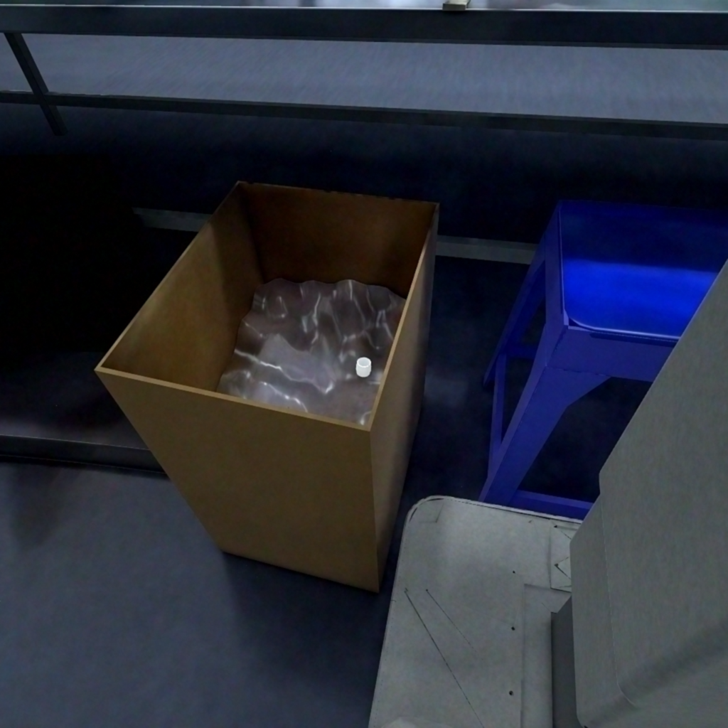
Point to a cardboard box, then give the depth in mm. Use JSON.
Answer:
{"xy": [279, 474], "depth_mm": 609}

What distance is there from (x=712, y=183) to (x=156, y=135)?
2.044 m

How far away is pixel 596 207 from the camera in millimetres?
729

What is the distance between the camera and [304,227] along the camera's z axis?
0.845 m

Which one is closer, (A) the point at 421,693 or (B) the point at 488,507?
(A) the point at 421,693

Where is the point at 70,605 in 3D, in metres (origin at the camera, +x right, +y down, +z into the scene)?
(-0.501, 0.411, 0.867)

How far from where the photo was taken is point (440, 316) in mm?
1294

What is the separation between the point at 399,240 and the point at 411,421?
0.317m

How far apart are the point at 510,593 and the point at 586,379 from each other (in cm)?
27.7

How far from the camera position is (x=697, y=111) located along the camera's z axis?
199.0cm

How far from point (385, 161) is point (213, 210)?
637 millimetres

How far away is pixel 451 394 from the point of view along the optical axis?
1.127 m

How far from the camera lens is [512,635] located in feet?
1.931

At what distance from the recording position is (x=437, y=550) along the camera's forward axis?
2.158 ft

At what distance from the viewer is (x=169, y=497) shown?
3.257 feet

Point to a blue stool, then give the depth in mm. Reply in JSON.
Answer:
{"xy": [656, 286], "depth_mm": 616}

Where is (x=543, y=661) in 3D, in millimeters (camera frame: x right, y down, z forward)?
(202, 335, 573)

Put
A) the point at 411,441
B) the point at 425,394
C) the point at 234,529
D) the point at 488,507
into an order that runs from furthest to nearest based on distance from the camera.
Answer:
1. the point at 425,394
2. the point at 411,441
3. the point at 234,529
4. the point at 488,507
